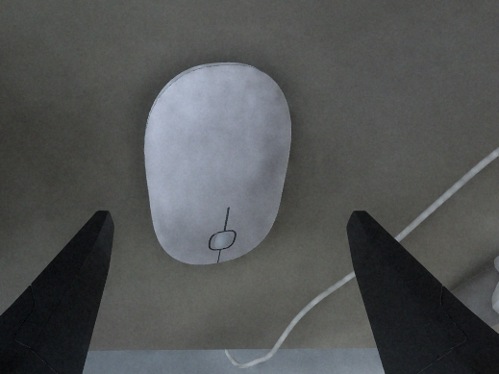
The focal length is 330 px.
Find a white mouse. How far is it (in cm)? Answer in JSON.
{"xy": [202, 146], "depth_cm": 10.8}
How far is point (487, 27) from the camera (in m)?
0.136
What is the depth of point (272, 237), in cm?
19.1
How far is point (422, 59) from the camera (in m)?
0.139
